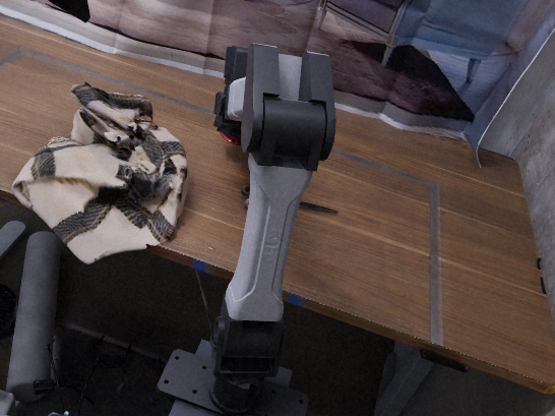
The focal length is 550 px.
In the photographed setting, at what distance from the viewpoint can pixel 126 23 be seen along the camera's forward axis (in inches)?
54.30

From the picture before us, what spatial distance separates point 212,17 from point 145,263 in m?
1.044

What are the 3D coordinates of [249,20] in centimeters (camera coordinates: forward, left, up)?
(132.7, 6.7, 44.9)

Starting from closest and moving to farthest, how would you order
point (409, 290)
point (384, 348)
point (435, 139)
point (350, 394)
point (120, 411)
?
point (409, 290) < point (435, 139) < point (120, 411) < point (350, 394) < point (384, 348)

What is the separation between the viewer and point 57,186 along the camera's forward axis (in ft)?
3.006

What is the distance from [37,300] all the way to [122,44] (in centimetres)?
83.2

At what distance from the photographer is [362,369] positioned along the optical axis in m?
1.924

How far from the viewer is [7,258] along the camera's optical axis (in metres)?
1.929

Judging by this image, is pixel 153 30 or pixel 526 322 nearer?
pixel 526 322

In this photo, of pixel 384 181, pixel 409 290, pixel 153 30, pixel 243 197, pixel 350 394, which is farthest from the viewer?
pixel 350 394

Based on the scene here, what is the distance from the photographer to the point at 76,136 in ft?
3.368

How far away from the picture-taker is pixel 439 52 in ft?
4.402

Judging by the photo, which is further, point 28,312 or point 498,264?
point 28,312

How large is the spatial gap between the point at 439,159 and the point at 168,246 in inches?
30.20

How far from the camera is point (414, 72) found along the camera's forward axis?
1379 mm

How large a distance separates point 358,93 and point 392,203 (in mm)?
373

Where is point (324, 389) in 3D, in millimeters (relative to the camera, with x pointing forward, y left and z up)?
(1827, -155, -595)

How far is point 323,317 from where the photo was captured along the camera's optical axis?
6.774ft

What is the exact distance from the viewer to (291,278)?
0.947 m

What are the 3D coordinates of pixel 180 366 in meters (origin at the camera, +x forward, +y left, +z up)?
(0.756, 0.133, -0.217)

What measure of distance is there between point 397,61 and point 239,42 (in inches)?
15.53

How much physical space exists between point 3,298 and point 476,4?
1549 millimetres

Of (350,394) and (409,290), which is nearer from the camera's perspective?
(409,290)
